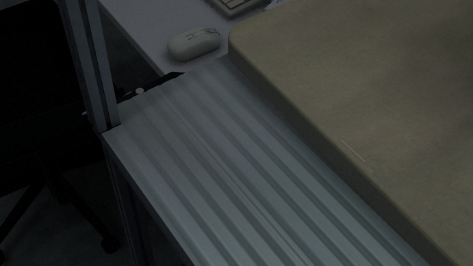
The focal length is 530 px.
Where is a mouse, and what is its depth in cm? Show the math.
Position in the image: (195, 42)
Edge pixels: (188, 30), (199, 57)
Apparent span = √((199 − 188)² + (57 − 30)²) = 29 px
Actual span ≈ 5.8 cm
Distance = focal length × actual span ÷ apparent span = 530 × 5.8 ÷ 29 = 106.0 cm
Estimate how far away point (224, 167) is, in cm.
78.3
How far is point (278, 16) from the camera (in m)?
0.922
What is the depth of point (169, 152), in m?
0.808
